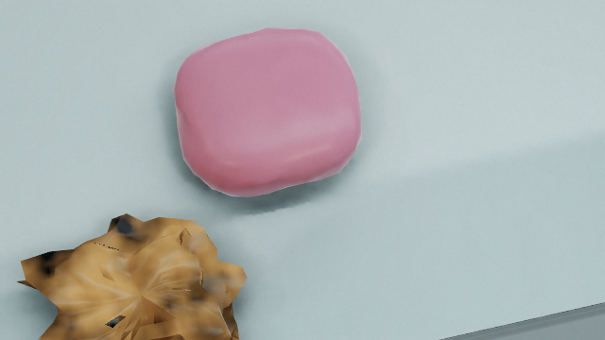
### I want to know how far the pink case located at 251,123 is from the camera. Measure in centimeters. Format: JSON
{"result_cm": 59.2}

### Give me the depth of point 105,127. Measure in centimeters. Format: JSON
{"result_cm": 62.9}

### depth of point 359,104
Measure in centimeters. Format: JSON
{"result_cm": 60.8}

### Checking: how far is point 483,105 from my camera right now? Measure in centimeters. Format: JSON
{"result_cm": 63.4}

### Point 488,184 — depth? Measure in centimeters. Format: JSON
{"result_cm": 61.7}

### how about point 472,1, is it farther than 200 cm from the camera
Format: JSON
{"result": false}

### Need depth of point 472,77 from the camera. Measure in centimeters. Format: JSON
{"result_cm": 64.0}

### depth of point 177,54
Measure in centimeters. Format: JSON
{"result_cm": 64.6}

